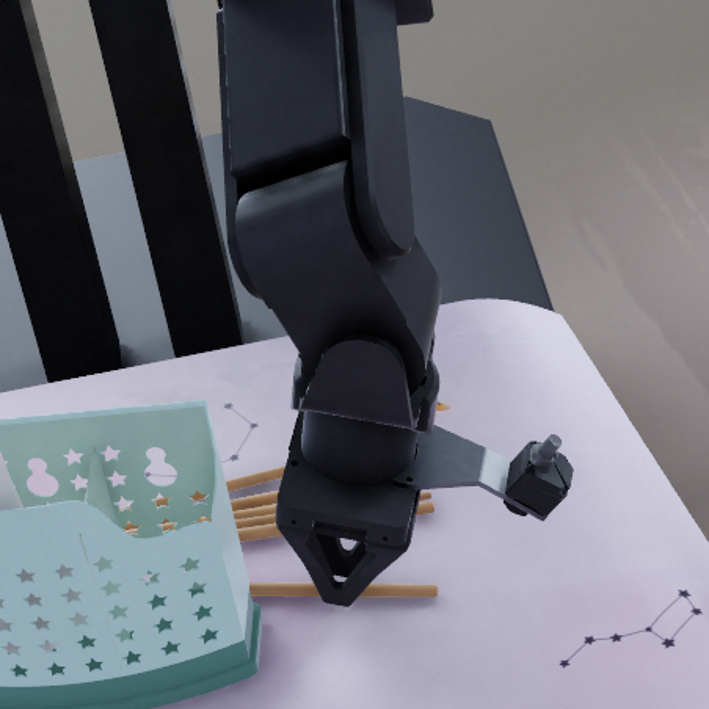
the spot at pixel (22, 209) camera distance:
1.73 m
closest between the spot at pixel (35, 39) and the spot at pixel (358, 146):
The spot at pixel (358, 146)
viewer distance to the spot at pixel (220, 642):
1.27 m
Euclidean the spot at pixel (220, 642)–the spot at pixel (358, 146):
0.28 m
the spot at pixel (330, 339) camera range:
1.17 m
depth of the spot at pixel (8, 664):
1.26 m
